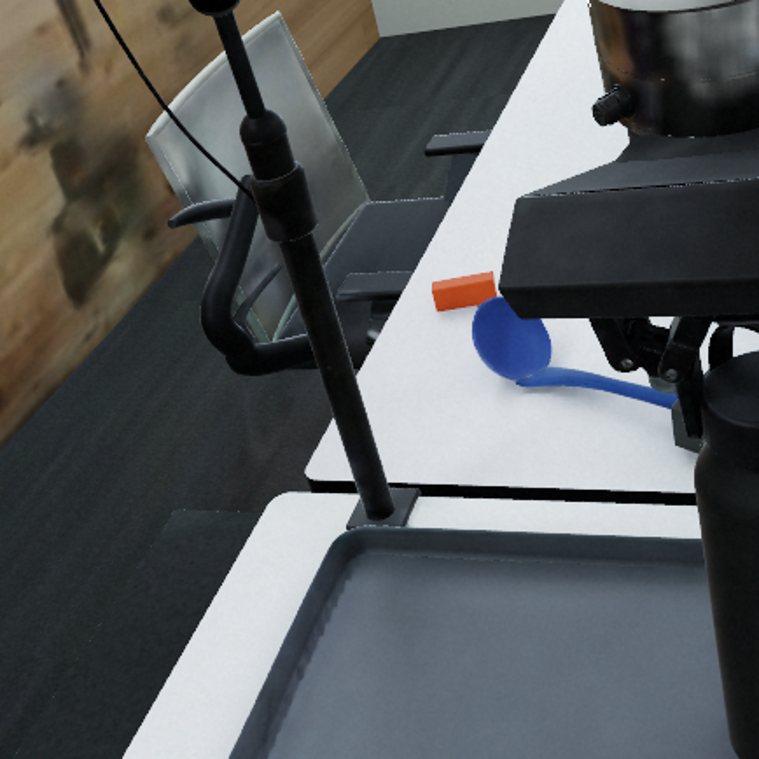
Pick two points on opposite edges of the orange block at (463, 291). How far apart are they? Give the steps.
Physical size ≈ 6.4 cm
Endpoints: (433, 297), (496, 286)
Size in the image = √((496 - 433)² + (297 - 286)²) = 64 px
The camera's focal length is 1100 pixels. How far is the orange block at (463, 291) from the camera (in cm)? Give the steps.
Depth = focal length × physical size / size in the image = 1100 × 6.4 / 64 = 110.0 cm
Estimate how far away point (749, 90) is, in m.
0.331
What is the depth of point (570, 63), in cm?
159.0
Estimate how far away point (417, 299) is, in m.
1.154
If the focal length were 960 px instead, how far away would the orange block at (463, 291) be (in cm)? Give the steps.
Depth = focal length × physical size / size in the image = 960 × 6.4 / 64 = 96.0 cm
